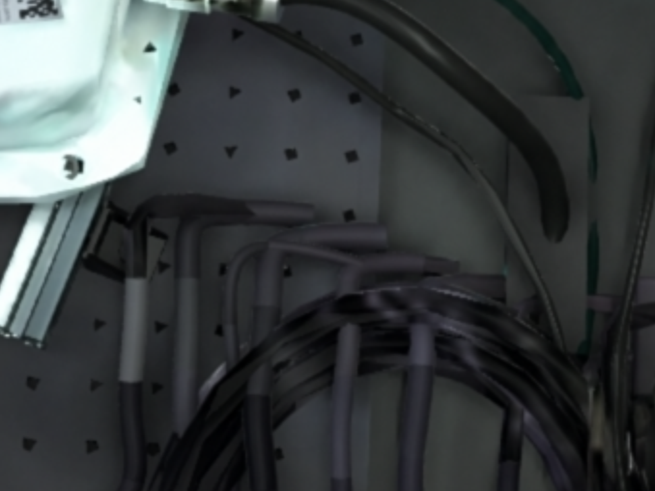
Question: Does the point at (470, 76) fall at a range of less than 3 metres from the camera?
A. Yes B. No
Answer: A.

Question: Does the point at (489, 101) fall at a range of less than 0.9 metres from the camera?
A. No B. Yes
Answer: A.

Question: Does the point at (85, 447) fall at a range of less than 0.8 metres from the camera?
A. Yes B. No
Answer: B.

